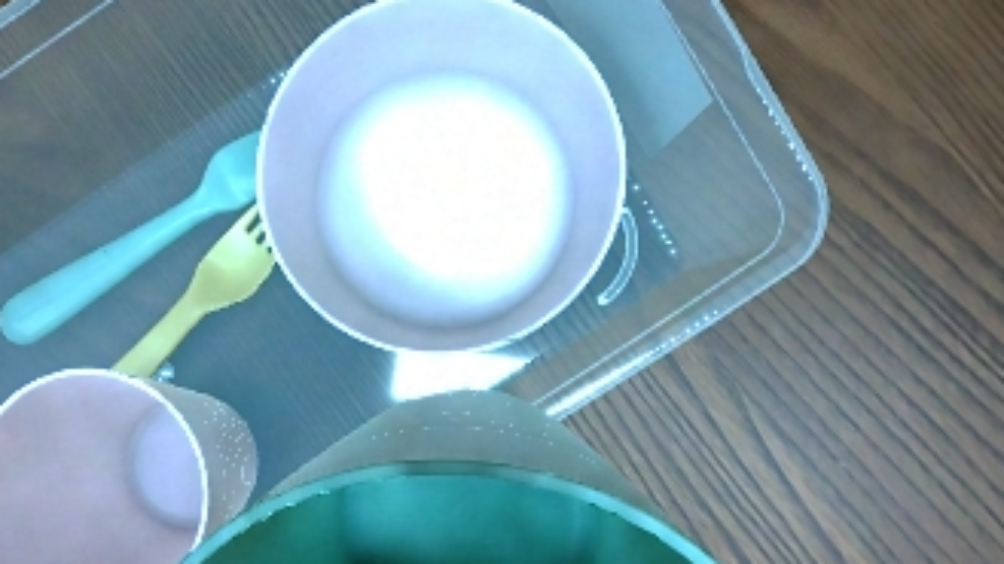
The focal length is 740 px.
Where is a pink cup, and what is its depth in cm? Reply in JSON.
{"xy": [129, 501], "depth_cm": 29.6}
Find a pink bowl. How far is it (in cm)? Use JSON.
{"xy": [514, 150], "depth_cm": 27.8}
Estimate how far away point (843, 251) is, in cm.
28.8
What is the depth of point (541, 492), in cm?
15.4
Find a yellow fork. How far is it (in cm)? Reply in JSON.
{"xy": [242, 260], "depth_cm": 30.1}
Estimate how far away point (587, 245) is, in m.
0.245
